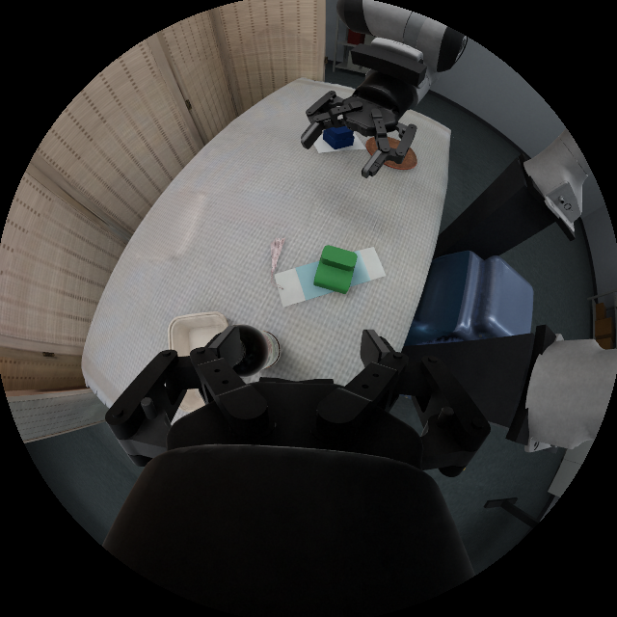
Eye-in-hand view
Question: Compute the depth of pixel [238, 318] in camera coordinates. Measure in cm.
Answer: about 39.6 centimetres

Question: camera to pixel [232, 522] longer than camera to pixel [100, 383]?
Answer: no

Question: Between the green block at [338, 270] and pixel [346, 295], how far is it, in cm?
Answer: about 5.4 centimetres

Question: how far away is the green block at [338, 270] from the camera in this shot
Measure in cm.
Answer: about 37.8 centimetres

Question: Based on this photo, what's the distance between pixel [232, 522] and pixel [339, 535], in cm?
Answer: about 1.1 centimetres

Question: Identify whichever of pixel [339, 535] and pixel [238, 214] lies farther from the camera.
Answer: pixel [238, 214]

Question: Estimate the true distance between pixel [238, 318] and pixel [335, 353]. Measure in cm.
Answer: about 19.1 centimetres

